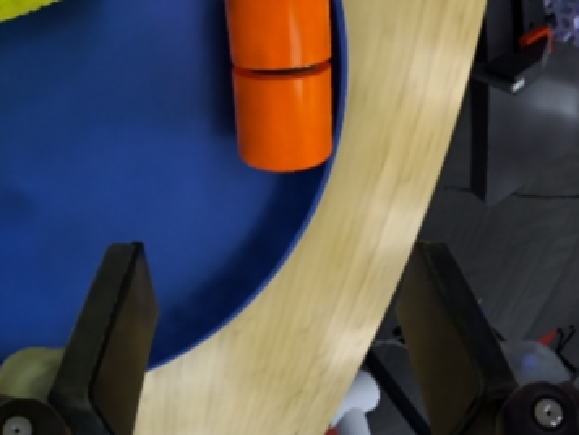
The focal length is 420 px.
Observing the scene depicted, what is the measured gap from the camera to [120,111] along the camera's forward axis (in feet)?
0.43

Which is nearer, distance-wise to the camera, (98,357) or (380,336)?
(98,357)

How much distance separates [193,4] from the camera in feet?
0.40

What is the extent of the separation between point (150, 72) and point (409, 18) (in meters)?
0.11

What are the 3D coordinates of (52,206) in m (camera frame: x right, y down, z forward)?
(-0.085, -0.002, 0.137)

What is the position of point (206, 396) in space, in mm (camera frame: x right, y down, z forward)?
(-48, 109, 237)

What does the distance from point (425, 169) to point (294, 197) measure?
0.08 meters

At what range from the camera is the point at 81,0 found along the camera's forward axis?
0.11m

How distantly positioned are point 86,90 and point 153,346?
11.5 cm

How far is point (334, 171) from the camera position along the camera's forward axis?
186mm

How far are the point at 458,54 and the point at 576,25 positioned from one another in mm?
220

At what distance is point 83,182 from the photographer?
13.7 cm

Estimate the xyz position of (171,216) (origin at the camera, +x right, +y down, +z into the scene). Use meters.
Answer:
(-0.046, 0.000, 0.160)

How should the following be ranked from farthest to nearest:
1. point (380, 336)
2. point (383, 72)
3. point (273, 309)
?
point (380, 336)
point (273, 309)
point (383, 72)

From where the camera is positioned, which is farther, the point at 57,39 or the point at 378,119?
the point at 378,119

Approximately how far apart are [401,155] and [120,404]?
171mm

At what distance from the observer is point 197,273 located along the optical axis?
18.0 centimetres

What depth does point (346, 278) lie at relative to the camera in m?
0.23

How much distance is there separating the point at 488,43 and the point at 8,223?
361mm

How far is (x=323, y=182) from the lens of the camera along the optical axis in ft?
0.52

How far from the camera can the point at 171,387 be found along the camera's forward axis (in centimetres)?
22.0

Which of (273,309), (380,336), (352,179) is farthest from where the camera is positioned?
(380,336)

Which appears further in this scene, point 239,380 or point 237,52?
point 239,380
